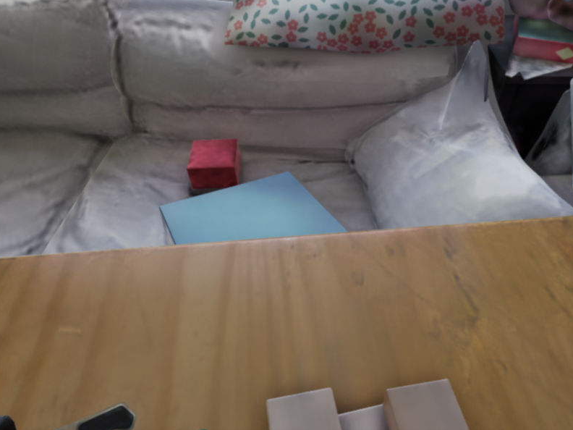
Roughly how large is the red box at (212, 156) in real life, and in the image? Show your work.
Physical span ≈ 13.1 cm
Edges: (212, 139), (214, 188)
Span in the image = sqrt((214 - 212)^2 + (188 - 139)^2) = 49 px
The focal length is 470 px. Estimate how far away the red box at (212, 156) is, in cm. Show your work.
Distance = focal length * physical span / span in the image = 470 * 13.1 / 49 = 125.7 cm
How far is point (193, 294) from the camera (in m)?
0.238
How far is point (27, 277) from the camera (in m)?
0.246
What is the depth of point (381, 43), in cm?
117.2
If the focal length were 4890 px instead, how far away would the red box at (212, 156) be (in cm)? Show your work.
Distance = focal length * physical span / span in the image = 4890 * 13.1 / 49 = 1307.3 cm
